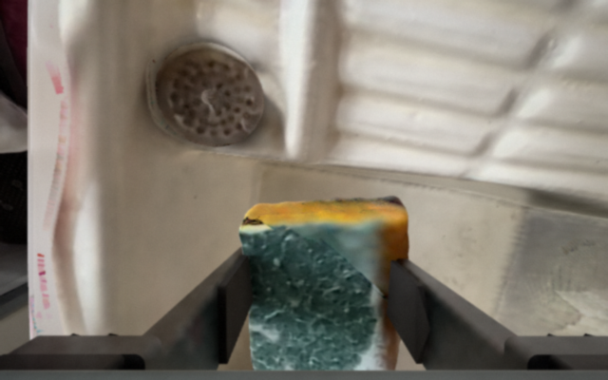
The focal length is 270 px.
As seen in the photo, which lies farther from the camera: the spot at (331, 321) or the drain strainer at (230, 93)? drain strainer at (230, 93)
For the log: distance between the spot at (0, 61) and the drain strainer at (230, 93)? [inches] 9.9
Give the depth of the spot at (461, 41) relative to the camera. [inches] 6.6
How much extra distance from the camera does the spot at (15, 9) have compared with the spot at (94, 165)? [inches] 4.5
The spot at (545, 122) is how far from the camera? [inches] 7.7
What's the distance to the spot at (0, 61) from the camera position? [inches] 9.9
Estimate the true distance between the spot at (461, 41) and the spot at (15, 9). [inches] 15.0
